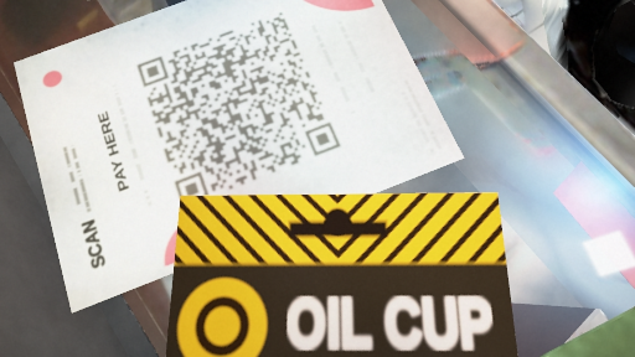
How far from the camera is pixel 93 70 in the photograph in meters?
0.254

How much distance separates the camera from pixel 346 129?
9.33 inches

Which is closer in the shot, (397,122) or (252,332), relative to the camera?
(252,332)

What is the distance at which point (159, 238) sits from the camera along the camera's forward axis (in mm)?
226

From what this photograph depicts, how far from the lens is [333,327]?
10.7 cm

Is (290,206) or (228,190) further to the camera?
(228,190)

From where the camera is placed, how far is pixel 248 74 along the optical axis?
0.249 meters

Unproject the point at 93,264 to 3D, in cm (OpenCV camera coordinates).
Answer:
(-11.8, 4.5, 22.4)

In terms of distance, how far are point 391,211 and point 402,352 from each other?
3.5cm

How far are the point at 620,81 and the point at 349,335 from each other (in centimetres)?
53.7

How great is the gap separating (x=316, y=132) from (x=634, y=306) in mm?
181

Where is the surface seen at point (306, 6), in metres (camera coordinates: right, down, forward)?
(-0.006, -0.105, 0.259)

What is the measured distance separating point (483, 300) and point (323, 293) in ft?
0.133

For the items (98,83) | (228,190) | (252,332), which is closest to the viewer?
(252,332)

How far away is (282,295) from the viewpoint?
0.109 meters

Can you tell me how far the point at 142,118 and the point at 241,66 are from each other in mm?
65

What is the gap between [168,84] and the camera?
249 millimetres

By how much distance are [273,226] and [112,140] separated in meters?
0.169

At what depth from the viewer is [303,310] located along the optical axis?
0.354ft

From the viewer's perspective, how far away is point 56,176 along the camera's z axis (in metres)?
0.238

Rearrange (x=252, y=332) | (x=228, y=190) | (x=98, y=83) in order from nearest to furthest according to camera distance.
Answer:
1. (x=252, y=332)
2. (x=228, y=190)
3. (x=98, y=83)

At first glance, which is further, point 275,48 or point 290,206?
point 275,48

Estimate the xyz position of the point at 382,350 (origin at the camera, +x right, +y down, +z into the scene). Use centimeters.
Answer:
(1.6, 4.2, 10.5)
